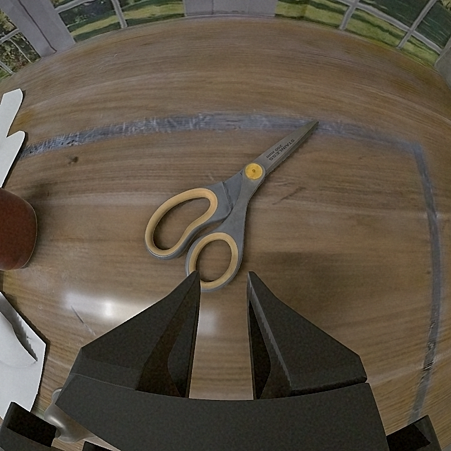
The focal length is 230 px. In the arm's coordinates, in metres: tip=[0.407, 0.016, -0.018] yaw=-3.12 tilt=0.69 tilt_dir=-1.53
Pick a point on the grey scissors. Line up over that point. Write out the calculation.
Grey scissors: pixel (232, 208)
Where the gripper would land: (226, 277)
Error right in the image ≈ 0.004 m
Error up in the image ≈ 0.056 m
Image right, in the arm's axes = (cos(yaw), sin(yaw)) = (cos(-3.12), sin(-3.12)) = (-1.000, -0.022)
Image up, in the arm's axes = (-sin(yaw), cos(yaw)) = (0.022, -1.000)
Move = error right * image right + error up * image up = 0.004 * (-1.000, -0.022) + 0.056 * (0.022, -1.000) = (-0.003, -0.056) m
New position = tip + move = (0.407, 0.016) + (-0.003, -0.056) = (0.404, -0.040) m
Length of the move = sqrt((-0.003)^2 + (-0.056)^2) = 0.056 m
Already lined up (within 0.02 m)? 0.056 >= 0.02, so no
